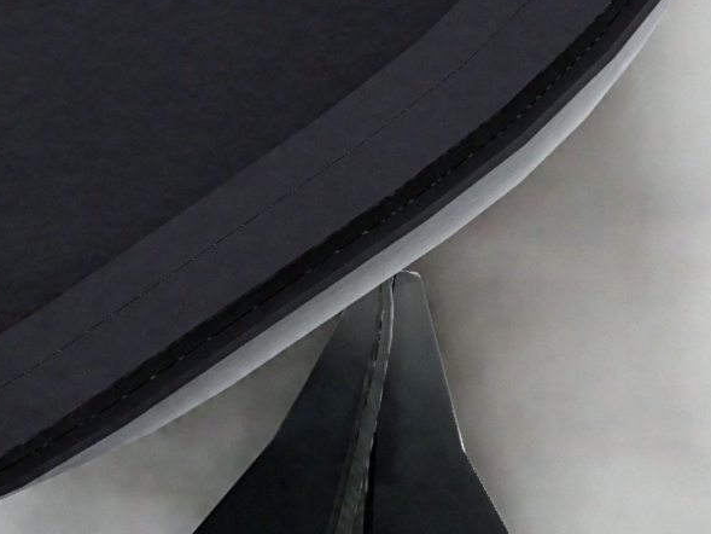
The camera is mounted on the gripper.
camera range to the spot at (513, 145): 0.061 meters
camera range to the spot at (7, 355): 0.062 meters
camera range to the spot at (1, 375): 0.061 meters
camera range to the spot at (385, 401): 0.088 meters
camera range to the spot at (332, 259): 0.063 meters
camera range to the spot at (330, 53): 0.108 meters
